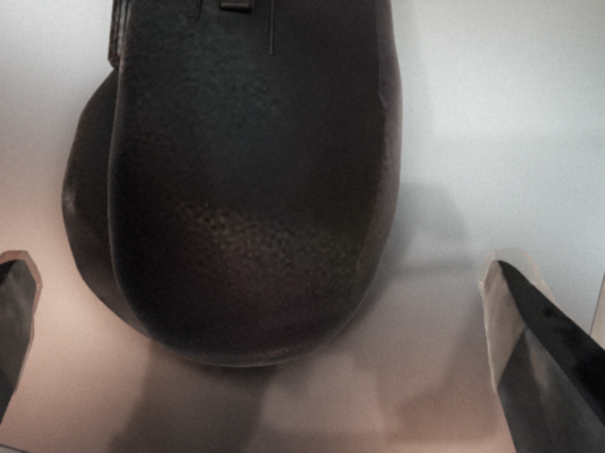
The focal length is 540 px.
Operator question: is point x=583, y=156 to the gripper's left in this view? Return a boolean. false
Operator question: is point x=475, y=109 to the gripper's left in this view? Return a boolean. false
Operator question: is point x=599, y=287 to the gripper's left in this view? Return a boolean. false
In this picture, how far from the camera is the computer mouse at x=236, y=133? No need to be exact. 10 centimeters
